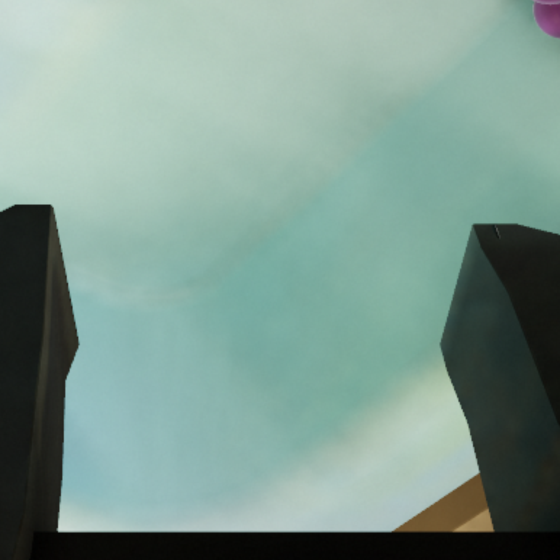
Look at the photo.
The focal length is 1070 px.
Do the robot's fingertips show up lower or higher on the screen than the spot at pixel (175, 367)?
higher

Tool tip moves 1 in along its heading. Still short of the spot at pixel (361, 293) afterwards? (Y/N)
Y

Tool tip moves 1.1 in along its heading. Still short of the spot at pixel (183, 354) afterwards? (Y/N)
Y

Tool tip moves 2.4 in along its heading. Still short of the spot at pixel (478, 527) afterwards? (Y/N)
Y

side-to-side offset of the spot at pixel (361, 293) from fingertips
0.025 m right

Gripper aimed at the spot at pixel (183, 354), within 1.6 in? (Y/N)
N

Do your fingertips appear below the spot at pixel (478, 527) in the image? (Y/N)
N

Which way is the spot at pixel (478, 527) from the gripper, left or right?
right

